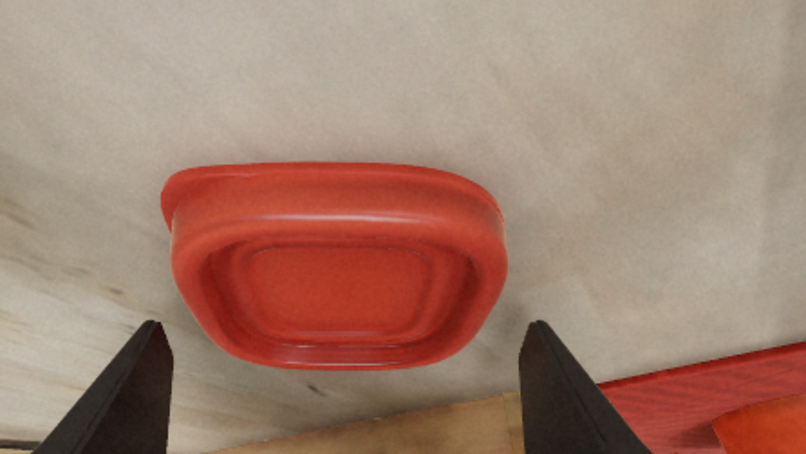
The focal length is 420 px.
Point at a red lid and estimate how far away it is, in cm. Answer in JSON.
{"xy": [257, 257], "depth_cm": 8.4}
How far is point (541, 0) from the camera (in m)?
0.050
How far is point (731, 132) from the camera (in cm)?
6.5
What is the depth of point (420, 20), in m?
0.051
